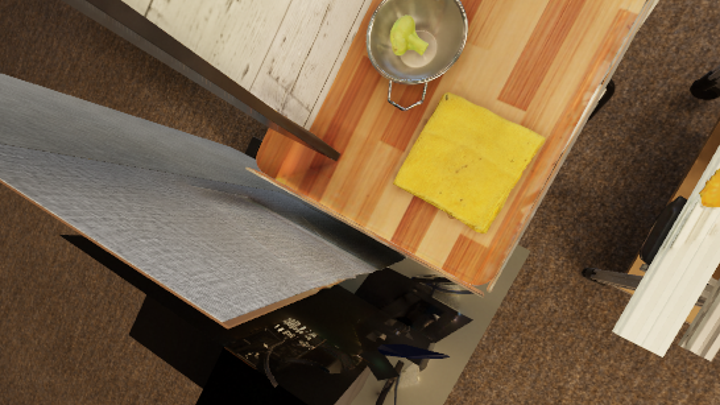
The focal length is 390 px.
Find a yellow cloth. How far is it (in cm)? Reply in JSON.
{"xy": [450, 173], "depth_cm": 38.8}
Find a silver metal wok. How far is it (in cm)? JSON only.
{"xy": [451, 29], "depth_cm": 38.6}
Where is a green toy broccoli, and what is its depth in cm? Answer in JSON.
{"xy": [402, 25], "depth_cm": 38.0}
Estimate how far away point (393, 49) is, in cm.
39.0
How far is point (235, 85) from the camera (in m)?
0.252
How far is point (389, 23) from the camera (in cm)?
39.9
